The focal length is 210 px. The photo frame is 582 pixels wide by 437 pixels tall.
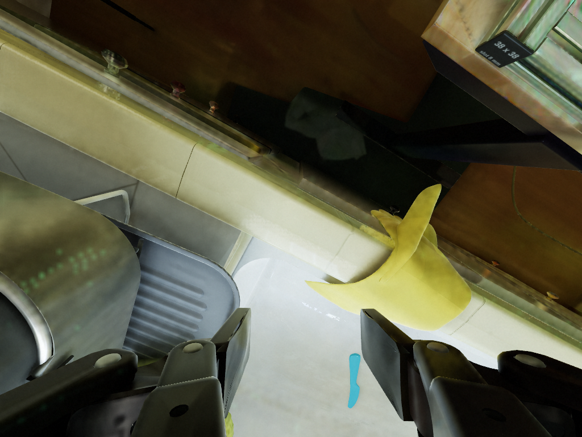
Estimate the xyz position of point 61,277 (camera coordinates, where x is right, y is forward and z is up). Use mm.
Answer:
(-117, 109, -30)

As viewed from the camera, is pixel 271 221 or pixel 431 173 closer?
pixel 271 221

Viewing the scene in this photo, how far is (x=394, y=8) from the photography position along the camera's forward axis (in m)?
0.877

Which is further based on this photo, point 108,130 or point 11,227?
point 108,130

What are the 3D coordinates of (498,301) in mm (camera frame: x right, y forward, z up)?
(228, 236, -91)

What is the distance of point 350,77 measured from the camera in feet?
3.134

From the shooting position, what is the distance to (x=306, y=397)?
526 millimetres

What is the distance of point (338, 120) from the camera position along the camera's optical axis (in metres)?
1.007

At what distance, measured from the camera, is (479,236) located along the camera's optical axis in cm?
115.4

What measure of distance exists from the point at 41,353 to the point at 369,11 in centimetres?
128.2

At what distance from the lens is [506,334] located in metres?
0.223

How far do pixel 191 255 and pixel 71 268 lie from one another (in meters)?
0.066

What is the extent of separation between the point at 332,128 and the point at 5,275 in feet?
3.542

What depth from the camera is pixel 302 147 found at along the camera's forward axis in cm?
105.0

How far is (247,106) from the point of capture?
1005mm

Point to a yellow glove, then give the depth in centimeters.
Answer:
(413, 299), 19.7 centimeters

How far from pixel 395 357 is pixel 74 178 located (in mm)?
284

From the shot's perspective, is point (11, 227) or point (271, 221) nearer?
point (11, 227)

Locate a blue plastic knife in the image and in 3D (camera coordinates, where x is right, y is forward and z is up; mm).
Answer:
(354, 364), at (143, 484, -329)
